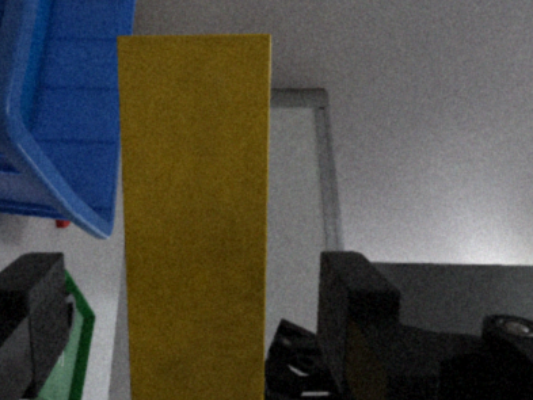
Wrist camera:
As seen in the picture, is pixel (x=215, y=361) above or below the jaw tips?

Pixel (x=215, y=361) appears below the jaw tips in the picture.

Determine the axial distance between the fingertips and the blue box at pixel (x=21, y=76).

Along the tool axis, the blue box at pixel (x=21, y=76) sits beyond the tool tip by 3.9in.

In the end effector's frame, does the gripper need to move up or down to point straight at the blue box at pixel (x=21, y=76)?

For pointing at the blue box at pixel (x=21, y=76), the required vertical shift in the gripper's own frame is up.

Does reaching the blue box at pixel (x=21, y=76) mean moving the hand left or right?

Relative to the end effector, the blue box at pixel (x=21, y=76) falls on the left.

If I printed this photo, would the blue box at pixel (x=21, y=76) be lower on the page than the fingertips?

No.

